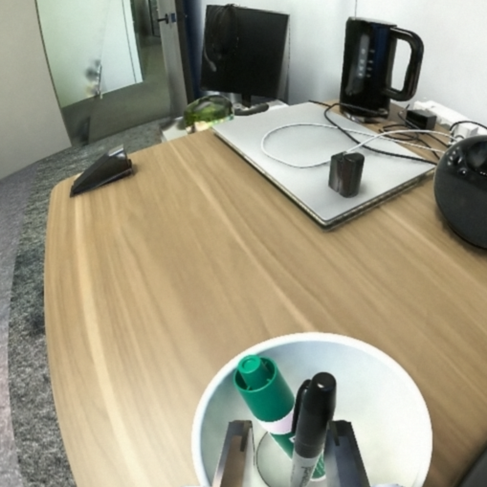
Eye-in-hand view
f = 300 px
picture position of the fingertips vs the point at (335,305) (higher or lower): lower
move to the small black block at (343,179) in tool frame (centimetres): 6 right, then 9 up, then 26 forward
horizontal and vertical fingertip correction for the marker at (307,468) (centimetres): 1 right, then 4 down
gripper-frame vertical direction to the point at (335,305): down
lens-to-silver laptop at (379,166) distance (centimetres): 39
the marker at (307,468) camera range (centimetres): 10
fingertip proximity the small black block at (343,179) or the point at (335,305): point at (335,305)
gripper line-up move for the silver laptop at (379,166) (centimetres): 13 right, then 11 up
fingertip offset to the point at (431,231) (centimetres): 17 right, then 4 up, then 25 forward
